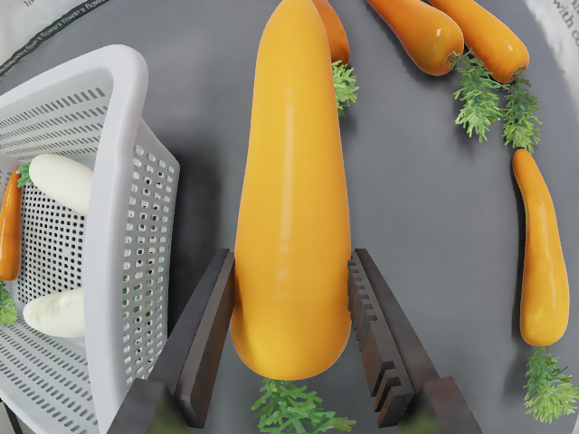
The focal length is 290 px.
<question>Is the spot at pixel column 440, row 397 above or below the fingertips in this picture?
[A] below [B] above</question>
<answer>A</answer>
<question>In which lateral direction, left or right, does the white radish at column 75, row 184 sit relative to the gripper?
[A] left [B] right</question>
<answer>A</answer>
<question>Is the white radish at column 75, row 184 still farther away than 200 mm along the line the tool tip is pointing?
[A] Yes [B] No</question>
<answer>B</answer>
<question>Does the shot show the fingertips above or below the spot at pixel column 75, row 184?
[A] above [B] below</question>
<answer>B</answer>
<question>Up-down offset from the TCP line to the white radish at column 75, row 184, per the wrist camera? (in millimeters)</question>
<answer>Up by 7 mm.</answer>
